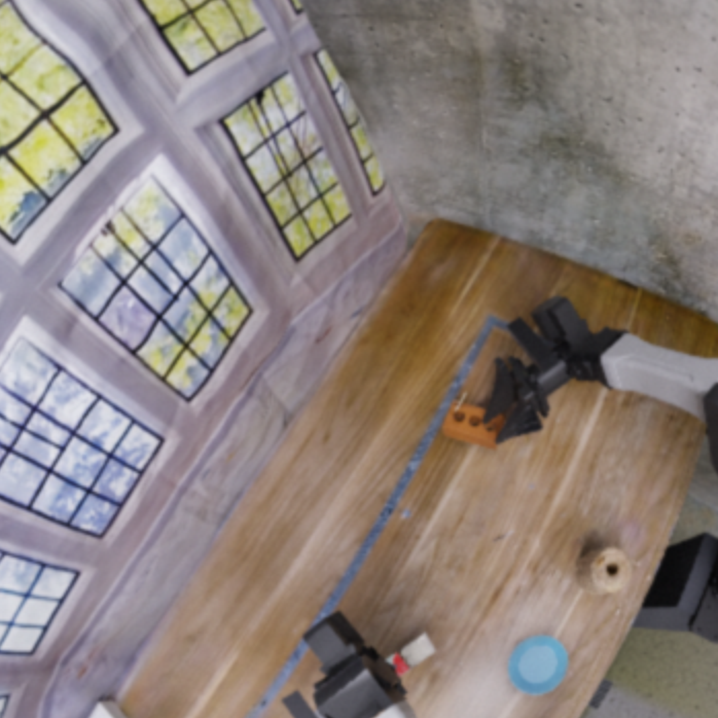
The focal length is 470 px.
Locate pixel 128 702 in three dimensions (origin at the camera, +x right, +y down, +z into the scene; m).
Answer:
(-0.466, 0.688, 0.693)

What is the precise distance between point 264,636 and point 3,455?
0.552 metres

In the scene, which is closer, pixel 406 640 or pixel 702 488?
pixel 406 640

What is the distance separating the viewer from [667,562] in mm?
739

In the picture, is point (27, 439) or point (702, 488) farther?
point (702, 488)

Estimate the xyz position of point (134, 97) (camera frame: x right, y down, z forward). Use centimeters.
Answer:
(-24.3, -29.6, 43.0)

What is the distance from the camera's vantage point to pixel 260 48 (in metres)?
0.550

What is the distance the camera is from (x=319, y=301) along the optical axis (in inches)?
33.13

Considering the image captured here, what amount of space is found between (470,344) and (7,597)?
2.921 ft

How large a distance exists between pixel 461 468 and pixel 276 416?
0.359m

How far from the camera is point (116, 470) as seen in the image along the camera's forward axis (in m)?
0.552

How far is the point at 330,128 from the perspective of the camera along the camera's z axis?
0.727 meters

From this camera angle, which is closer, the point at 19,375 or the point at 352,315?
the point at 19,375

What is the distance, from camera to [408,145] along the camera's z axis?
0.953 m

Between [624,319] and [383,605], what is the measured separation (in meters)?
0.718

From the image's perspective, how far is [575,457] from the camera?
75.6 cm

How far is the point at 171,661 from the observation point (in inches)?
28.61
